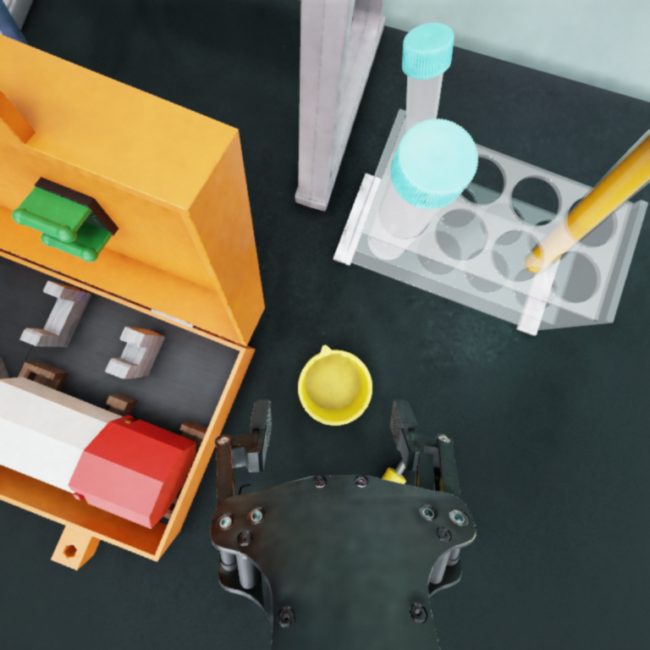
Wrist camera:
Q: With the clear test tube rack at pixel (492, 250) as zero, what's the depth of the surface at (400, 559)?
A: approximately -9.0 cm
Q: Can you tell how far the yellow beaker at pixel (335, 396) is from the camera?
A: approximately 25.2 cm
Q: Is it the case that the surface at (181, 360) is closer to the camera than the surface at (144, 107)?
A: no
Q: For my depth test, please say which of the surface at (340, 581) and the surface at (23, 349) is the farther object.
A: the surface at (23, 349)
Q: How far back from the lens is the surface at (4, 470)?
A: approximately 23.0 cm
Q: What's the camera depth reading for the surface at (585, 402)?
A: approximately 26.2 cm
